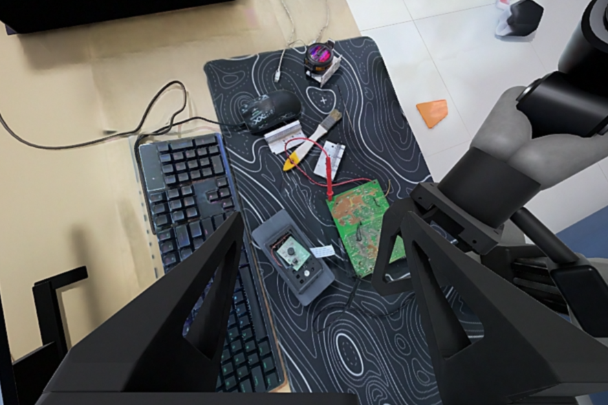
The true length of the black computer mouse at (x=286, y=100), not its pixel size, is 12 cm.
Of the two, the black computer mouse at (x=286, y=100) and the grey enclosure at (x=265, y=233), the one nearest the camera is the grey enclosure.
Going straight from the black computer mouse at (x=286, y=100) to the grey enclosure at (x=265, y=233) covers 26 cm.
